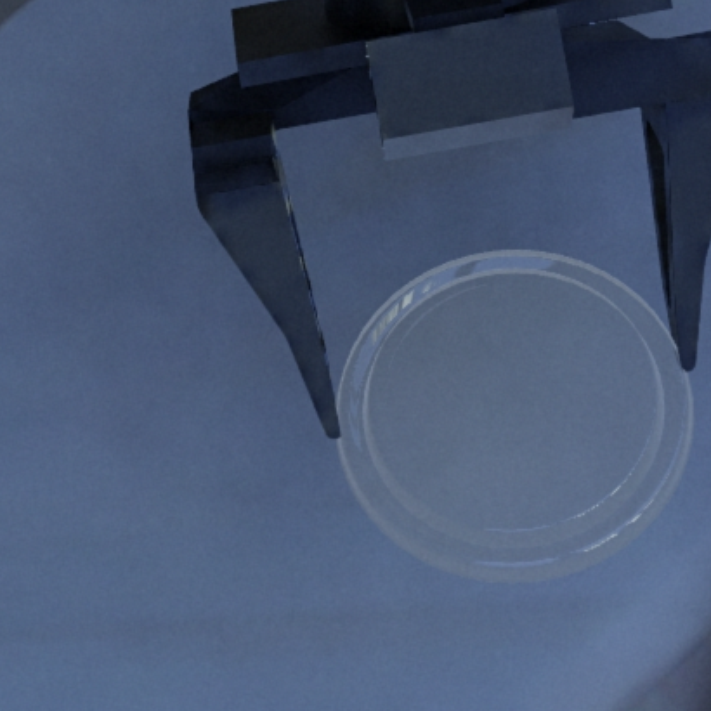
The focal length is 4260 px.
distance from point (616,13) to the clear plastic lid @ (580,443) is roughly 11 cm
The clear plastic lid @ (580,443) is at a depth of 103 cm.
Point (385,14) sits 100 cm from the camera.
The depth of point (616,13) is 99 cm.
Point (703,254) sits 102 cm from the camera.
The camera is separated from point (477,99) by 93 cm.
